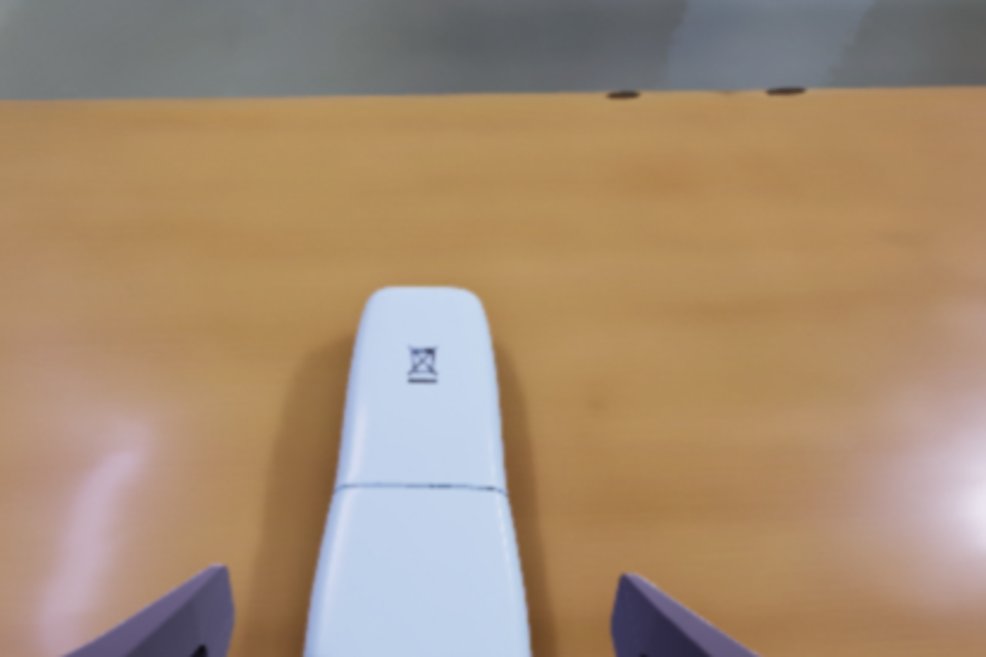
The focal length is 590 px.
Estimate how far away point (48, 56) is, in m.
1.16
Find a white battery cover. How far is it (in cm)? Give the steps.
Location: (430, 419)
Edges: (348, 388), (498, 392)
Apparent size = sqrt((498 - 348)^2 + (392 - 388)^2) = 150 px
Actual size ≈ 4.1 cm
Distance from the camera = focal length * actual size / apparent size = 590 * 4.1 / 150 = 16.1 cm
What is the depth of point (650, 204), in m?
0.24
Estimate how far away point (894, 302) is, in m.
0.21
